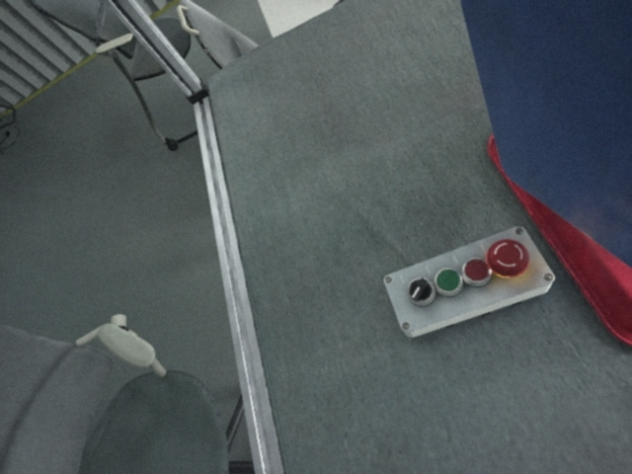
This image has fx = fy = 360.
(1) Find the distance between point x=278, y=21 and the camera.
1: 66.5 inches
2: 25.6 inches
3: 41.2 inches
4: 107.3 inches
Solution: 3
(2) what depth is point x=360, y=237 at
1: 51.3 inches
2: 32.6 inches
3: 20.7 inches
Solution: 3
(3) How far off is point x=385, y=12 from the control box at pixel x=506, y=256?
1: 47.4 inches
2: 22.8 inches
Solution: 2
